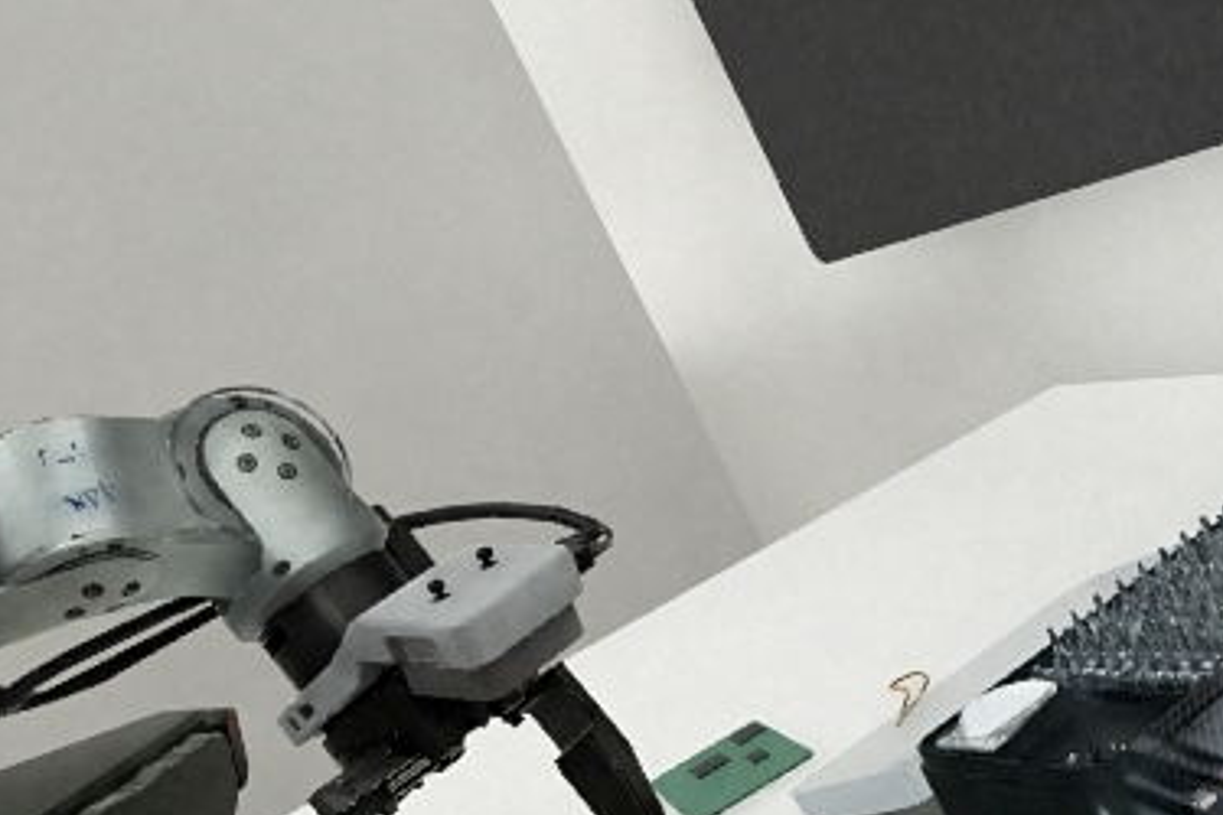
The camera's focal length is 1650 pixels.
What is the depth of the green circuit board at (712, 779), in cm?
66.2
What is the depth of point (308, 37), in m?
1.842
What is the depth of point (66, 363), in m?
1.778
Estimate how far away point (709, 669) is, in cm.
83.9
